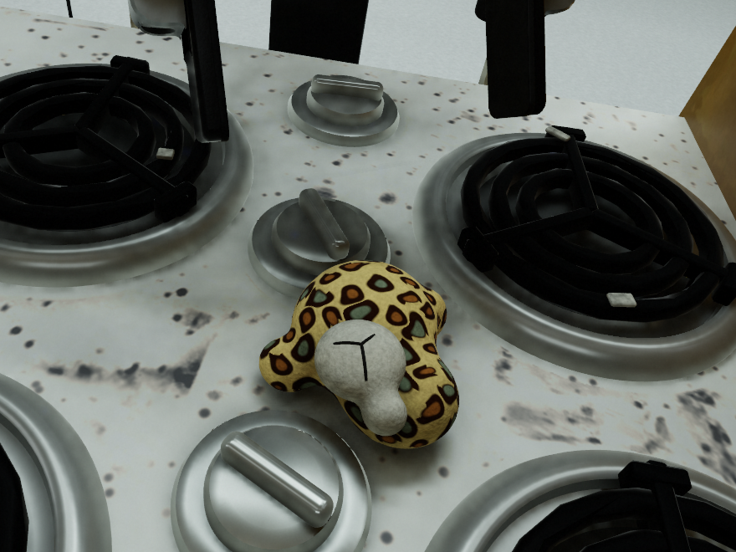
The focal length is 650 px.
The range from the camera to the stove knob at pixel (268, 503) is 16.1cm.
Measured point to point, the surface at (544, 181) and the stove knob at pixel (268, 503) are 17.1cm apart.
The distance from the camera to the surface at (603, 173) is 28.0cm.
